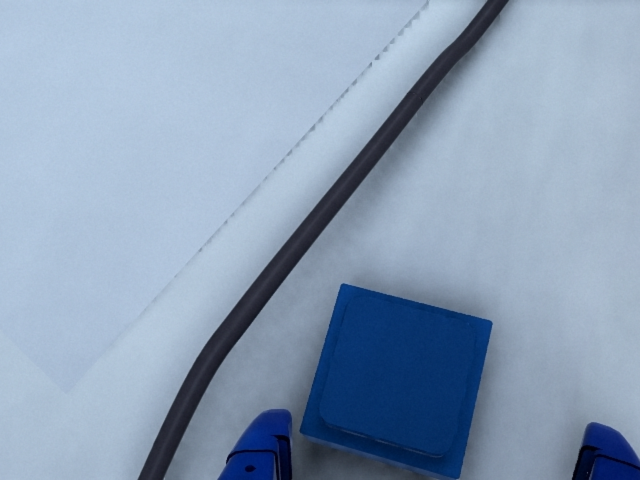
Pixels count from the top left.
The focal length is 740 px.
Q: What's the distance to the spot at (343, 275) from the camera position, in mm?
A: 175 mm
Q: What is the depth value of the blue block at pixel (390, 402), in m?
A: 0.141 m
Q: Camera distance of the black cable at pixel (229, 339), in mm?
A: 138 mm
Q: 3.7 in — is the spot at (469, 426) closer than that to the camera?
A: No
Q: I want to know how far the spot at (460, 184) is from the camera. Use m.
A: 0.180 m
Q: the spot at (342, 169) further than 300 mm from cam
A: No
